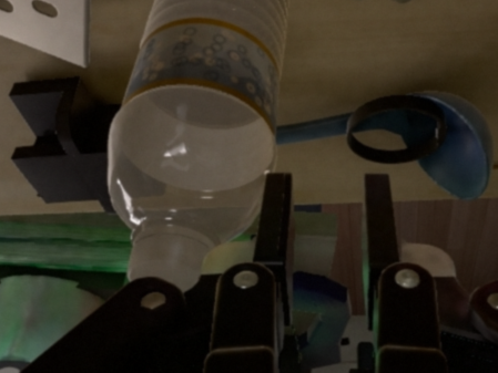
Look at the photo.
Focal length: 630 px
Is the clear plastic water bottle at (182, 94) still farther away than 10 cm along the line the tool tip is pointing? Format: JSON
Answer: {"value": false}
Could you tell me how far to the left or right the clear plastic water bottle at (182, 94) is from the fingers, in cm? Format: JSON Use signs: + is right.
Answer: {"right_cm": -5.1}
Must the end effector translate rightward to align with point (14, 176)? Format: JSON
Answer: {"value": false}
